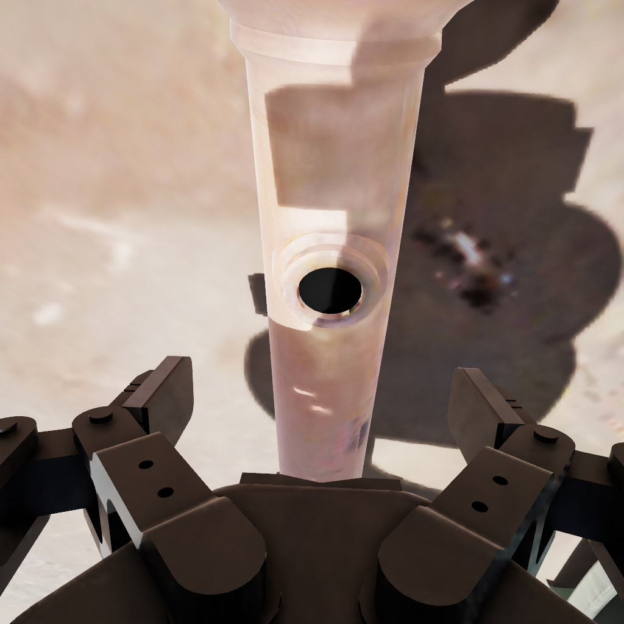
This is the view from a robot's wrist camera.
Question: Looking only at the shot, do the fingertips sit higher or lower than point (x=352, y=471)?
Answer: The fingertips are higher in the shot.

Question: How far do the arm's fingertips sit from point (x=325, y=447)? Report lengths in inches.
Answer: Roughly 1.6 in.

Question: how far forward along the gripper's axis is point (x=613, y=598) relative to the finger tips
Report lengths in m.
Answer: About 0.152 m, forward only.

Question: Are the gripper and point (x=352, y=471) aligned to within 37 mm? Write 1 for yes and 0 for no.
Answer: 0

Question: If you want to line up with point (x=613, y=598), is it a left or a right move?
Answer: Confirmed: right.

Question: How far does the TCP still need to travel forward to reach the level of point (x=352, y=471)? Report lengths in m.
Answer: Estimated 0.033 m.

